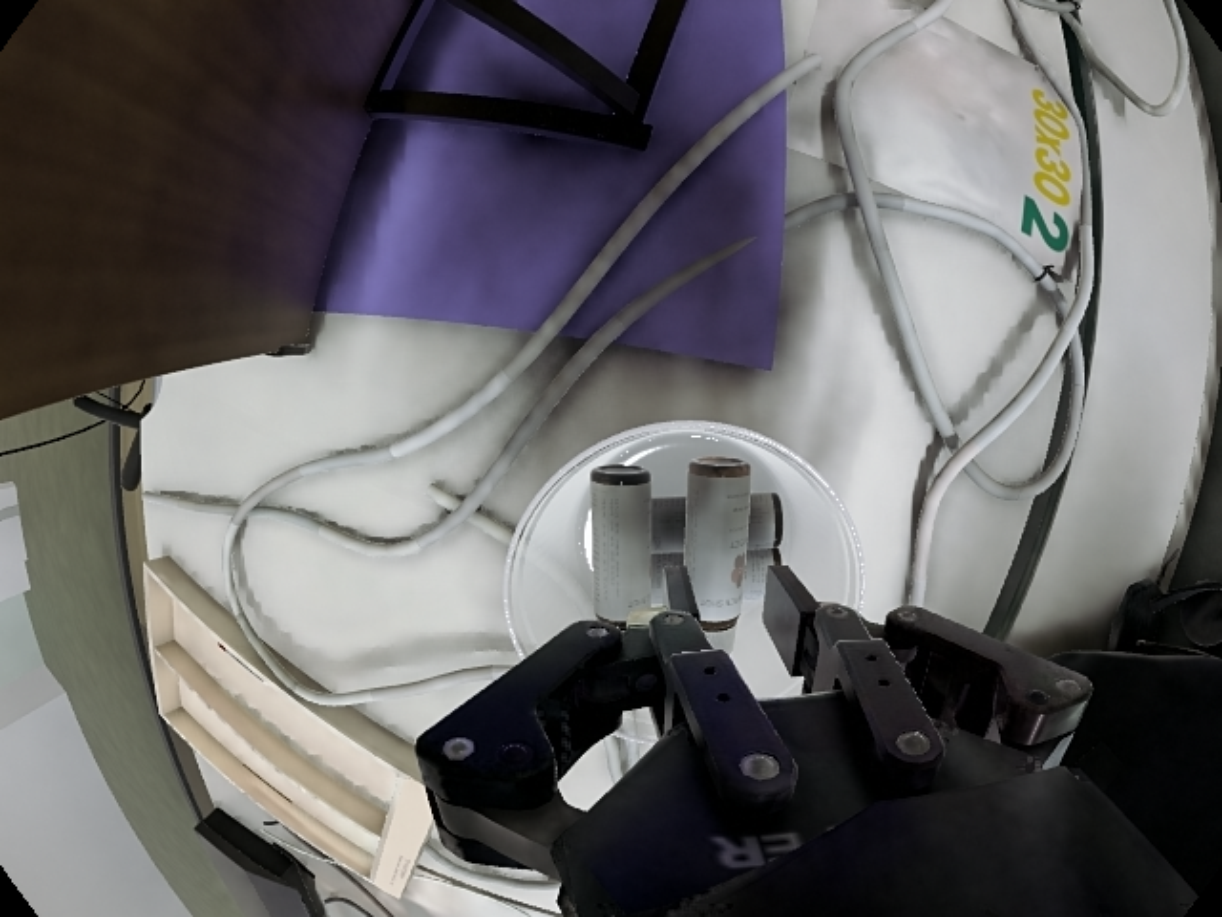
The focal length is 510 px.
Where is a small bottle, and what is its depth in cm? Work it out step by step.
Location: (619, 554)
Endpoints: (591, 548), (651, 548)
Apparent size = 651 - 591 = 60 px
Physical size ~ 2.2 cm
Distance = focal length * physical size / apparent size = 510 * 2.2 / 60 = 18.7 cm
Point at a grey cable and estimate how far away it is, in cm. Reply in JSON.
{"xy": [850, 75], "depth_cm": 15.9}
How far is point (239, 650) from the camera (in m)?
0.263
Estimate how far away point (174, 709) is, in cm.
32.1
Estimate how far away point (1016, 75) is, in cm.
15.3
